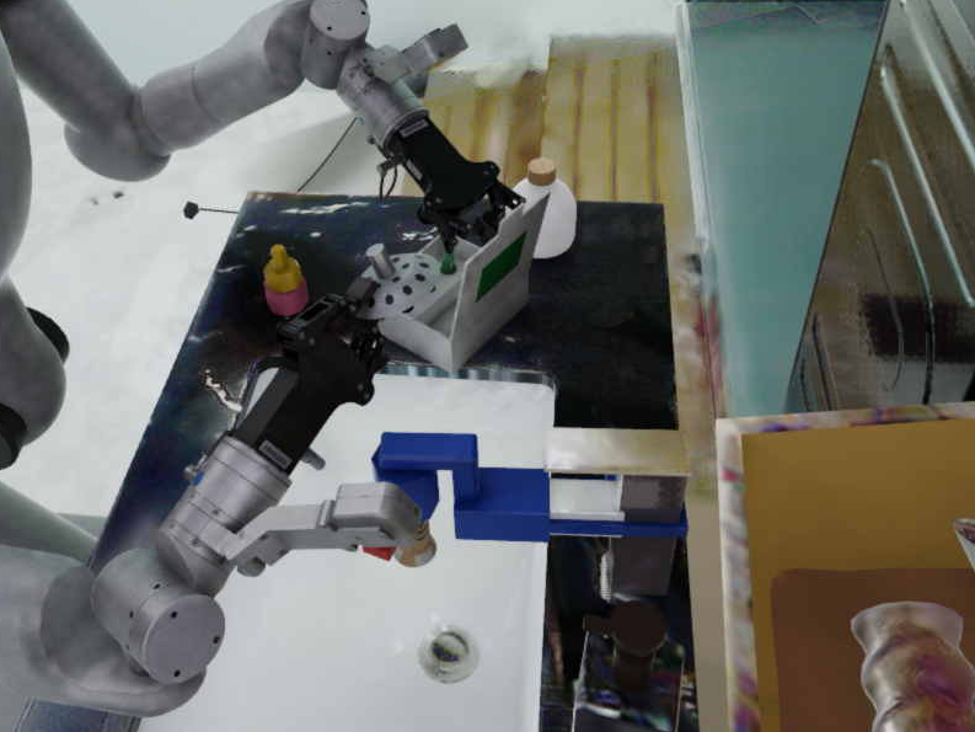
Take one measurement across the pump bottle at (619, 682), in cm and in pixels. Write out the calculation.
True size ≈ 6.7 cm
Edge pixels: (579, 678), (680, 689)
Size in pixels = sqrt((680 - 579)^2 + (689 - 678)^2) = 102 px
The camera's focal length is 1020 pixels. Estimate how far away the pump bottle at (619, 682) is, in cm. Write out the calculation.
Distance from the camera = focal length * true size / size in pixels = 1020 * 6.7 / 102 = 67.0 cm
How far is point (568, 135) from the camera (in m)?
2.469
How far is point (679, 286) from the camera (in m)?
2.045
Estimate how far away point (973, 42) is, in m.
0.894
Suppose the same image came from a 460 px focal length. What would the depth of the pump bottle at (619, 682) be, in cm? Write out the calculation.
Distance from the camera = focal length * true size / size in pixels = 460 * 6.7 / 102 = 30.2 cm
